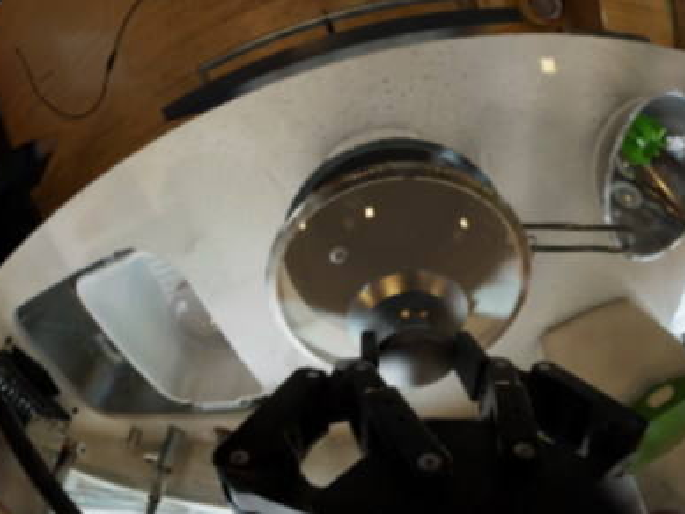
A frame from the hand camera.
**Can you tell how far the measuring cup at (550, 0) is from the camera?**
36.3 centimeters

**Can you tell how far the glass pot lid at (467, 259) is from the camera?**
16.4 centimeters

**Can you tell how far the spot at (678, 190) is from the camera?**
23.0 centimeters

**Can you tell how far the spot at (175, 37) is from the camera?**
93.8 centimeters

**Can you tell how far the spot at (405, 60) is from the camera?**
24.8 centimeters

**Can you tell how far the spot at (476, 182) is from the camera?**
15.3 centimeters

